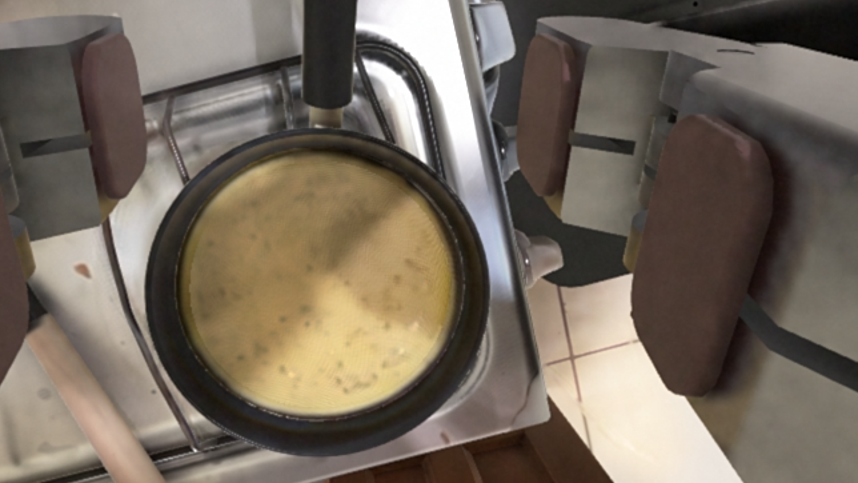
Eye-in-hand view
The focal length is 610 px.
**narrower than 5 centimeters, the yellow pancake at (372, 287)? (yes/no)**
no

**Please report the distance between the lens and the yellow pancake at (372, 287).**
About 26.3 centimeters.

**Taking depth into account, what's the distance between the wooden spatula at (107, 439) and the yellow pancake at (372, 287)?**
They're about 15.8 centimeters apart.

